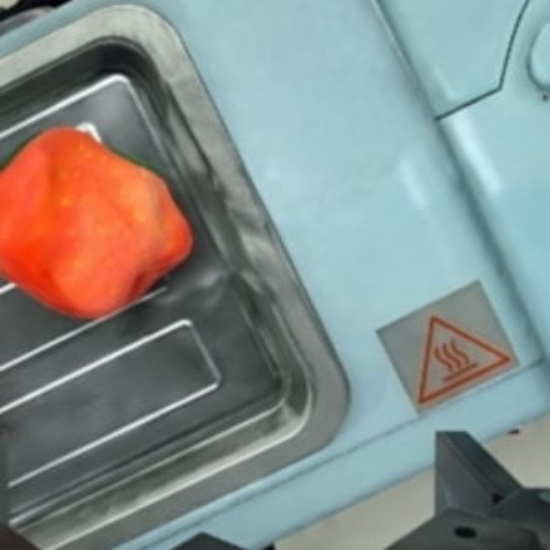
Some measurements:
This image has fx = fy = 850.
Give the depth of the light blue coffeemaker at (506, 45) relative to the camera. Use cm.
24.6 cm
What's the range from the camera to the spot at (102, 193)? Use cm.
22.4 cm
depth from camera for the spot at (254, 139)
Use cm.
25.4 cm
